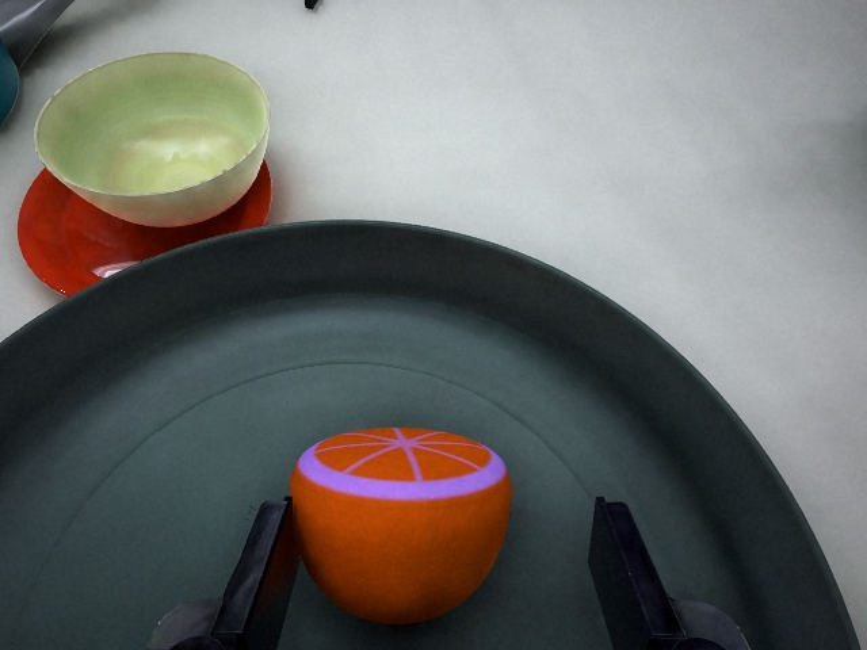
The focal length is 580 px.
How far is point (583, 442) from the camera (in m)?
0.185
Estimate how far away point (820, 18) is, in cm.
31.3
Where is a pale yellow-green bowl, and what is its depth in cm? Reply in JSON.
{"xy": [151, 125], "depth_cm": 24.3}
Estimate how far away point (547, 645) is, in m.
0.157
